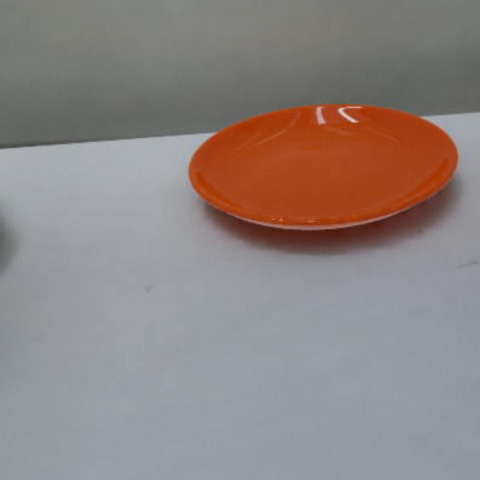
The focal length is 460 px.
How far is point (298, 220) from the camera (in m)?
0.216
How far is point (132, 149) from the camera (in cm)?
36.0
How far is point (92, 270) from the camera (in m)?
0.242
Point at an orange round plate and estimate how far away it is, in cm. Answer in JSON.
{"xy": [249, 171], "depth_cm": 29.2}
